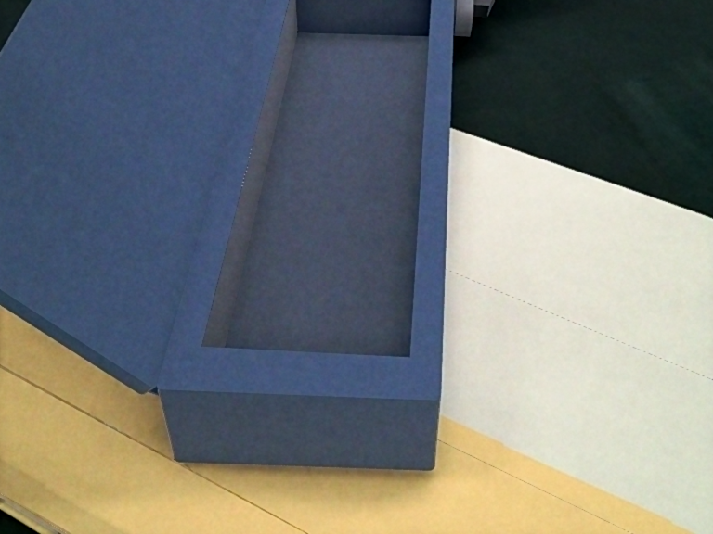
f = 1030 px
the surface at (x=81, y=368)/the surface at (x=543, y=101) closer to camera = the surface at (x=81, y=368)
measured depth of the surface at (x=169, y=343) = 0.202 metres
direct distance the surface at (x=169, y=343)–the surface at (x=81, y=368) = 0.038 metres
the surface at (x=500, y=306) distance from viewpoint = 0.242 metres
